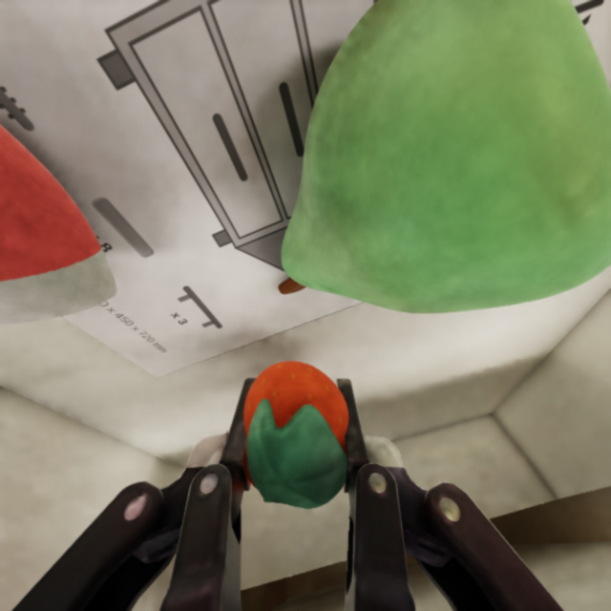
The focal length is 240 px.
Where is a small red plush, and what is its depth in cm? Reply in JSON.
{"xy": [288, 461], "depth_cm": 7.4}
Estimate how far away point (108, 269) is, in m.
0.061
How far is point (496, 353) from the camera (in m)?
0.201
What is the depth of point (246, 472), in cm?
8.4
